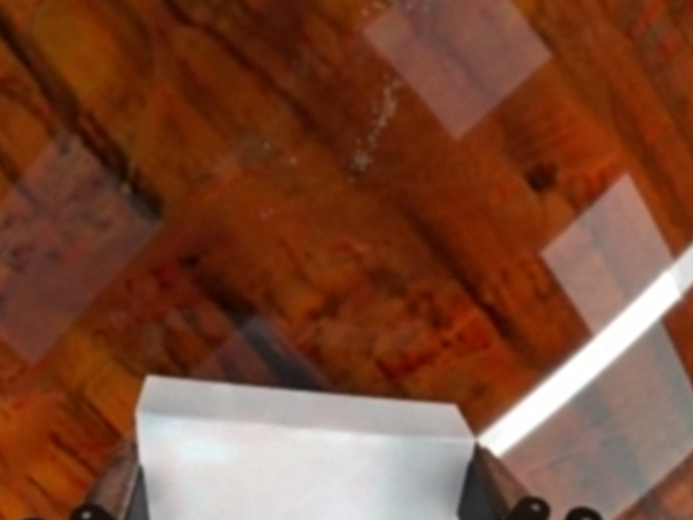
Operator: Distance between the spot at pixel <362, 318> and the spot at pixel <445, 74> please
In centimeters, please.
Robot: around 7.7 cm
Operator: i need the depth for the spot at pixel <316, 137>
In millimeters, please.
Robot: around 162 mm
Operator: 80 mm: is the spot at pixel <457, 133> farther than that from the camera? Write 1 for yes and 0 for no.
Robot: 1
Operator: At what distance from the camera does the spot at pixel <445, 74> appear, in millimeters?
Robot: around 163 mm
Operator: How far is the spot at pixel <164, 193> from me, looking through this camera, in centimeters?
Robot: around 16.0 cm
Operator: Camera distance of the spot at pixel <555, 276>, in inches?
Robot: around 7.3 in
